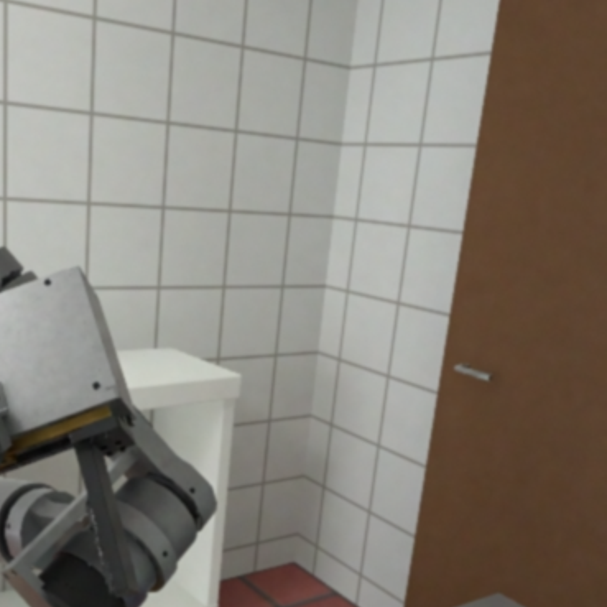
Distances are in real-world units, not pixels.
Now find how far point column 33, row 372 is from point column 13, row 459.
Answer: 4.8cm
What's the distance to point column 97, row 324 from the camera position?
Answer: 41.0cm
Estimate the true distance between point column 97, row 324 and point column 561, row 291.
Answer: 190.0cm
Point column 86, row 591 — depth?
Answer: 43.6cm
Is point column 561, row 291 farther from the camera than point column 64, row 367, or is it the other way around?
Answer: Point column 561, row 291
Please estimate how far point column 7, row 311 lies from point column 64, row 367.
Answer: 4.9cm
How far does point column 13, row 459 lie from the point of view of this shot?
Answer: 39.6cm
